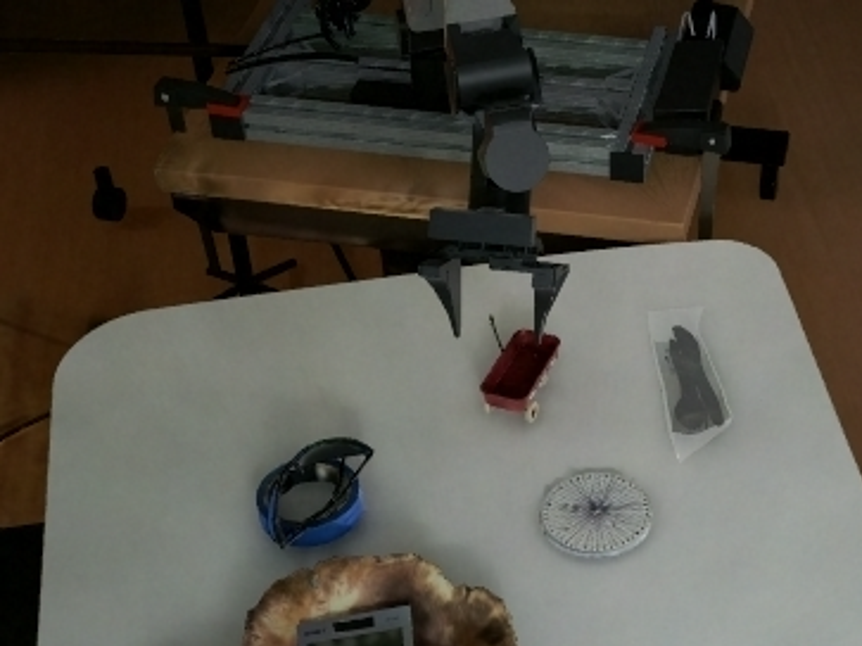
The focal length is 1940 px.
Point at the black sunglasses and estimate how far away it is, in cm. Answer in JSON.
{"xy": [352, 447], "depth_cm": 180.5}
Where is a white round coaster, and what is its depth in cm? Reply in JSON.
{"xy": [606, 492], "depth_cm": 179.1}
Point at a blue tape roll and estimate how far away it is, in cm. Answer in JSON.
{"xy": [324, 530], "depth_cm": 175.3}
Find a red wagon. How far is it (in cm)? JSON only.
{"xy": [509, 371], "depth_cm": 190.1}
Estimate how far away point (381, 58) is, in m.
2.340
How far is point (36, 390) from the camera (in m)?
3.050
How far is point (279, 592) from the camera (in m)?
1.663
